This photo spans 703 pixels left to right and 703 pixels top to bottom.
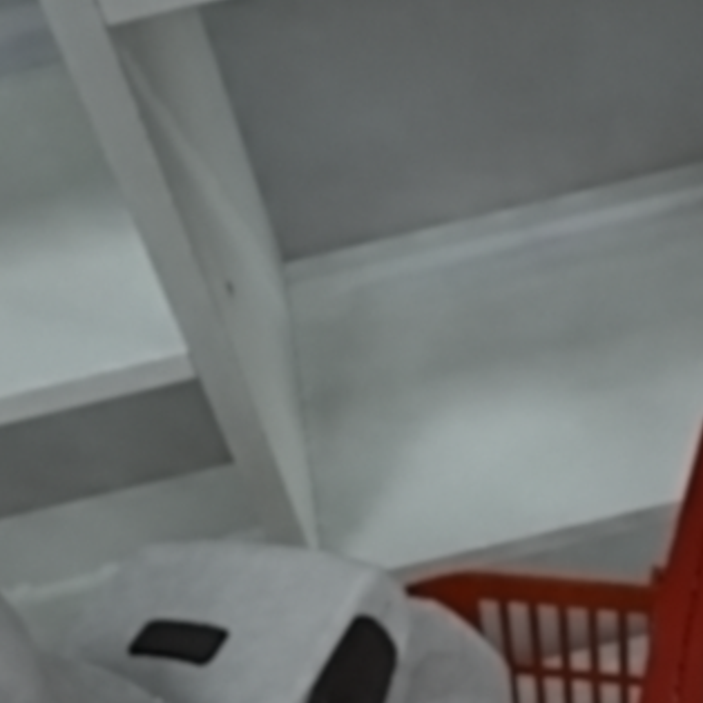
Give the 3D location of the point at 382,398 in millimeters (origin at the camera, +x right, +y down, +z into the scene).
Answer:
(13, 19, 572)

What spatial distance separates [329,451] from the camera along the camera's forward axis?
21.92 inches

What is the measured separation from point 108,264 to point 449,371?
164 millimetres

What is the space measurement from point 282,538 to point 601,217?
0.760 ft

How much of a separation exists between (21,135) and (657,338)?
259mm

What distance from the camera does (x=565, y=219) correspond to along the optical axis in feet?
2.070

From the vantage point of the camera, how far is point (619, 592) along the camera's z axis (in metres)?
0.419

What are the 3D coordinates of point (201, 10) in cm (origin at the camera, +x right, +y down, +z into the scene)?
(-6.0, -13.9, 59.0)

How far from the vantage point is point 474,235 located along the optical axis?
2.091 ft

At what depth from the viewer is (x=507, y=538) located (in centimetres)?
50.3

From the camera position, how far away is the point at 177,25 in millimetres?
494

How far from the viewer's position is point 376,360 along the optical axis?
590 millimetres

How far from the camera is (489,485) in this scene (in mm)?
524

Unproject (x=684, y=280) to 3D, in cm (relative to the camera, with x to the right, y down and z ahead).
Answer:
(14.0, -3.0, 58.4)

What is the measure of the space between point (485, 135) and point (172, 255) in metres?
0.272

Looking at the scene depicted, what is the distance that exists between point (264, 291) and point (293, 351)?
0.056 metres

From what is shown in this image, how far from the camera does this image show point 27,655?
0.650 ft

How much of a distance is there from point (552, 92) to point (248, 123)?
13.6 centimetres
